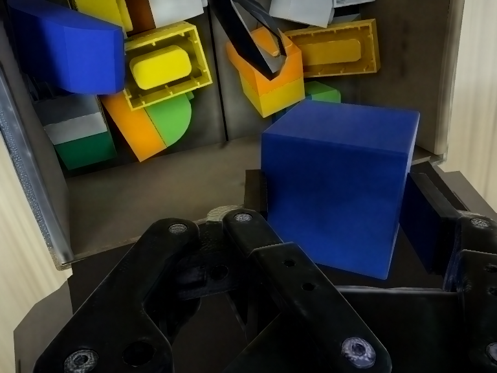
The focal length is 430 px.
How much reach is still needed along the approach axis to get level with the blue curved brick at pixel (99, 65) (millimeters)?
50

which way in the cam pic up or down so the jaws face the blue curved brick at pixel (99, 65)
up

